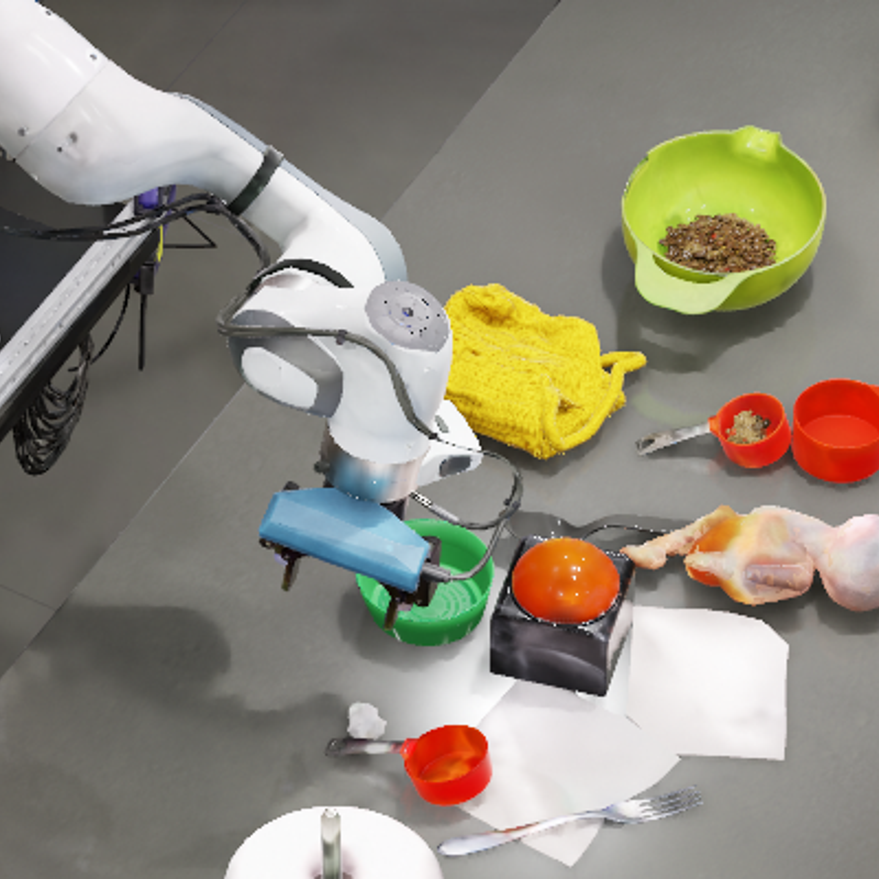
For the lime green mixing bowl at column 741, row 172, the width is 0.2m.
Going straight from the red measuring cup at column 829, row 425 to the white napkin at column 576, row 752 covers 0.4m.
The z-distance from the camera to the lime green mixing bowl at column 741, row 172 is 4.8m.
